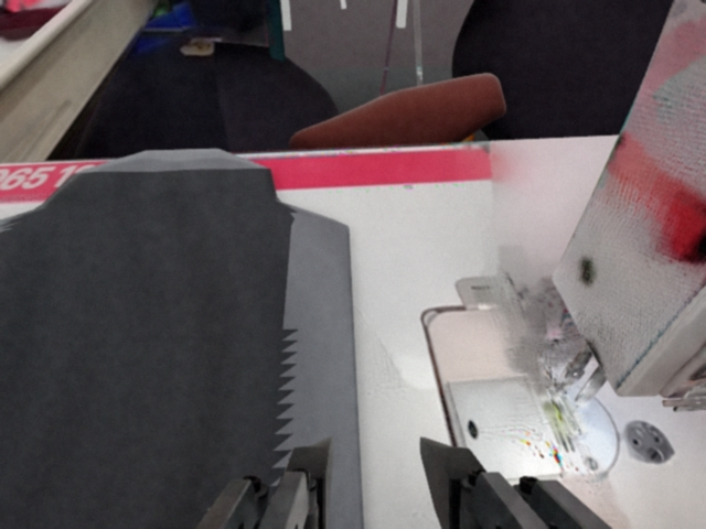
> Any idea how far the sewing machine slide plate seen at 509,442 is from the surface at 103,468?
around 229 mm
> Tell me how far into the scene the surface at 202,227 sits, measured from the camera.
around 382 mm
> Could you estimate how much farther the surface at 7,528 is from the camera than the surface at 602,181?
around 47 mm
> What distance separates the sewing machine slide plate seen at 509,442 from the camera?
around 256 mm
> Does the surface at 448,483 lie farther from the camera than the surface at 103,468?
no
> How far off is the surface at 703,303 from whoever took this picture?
around 129 mm
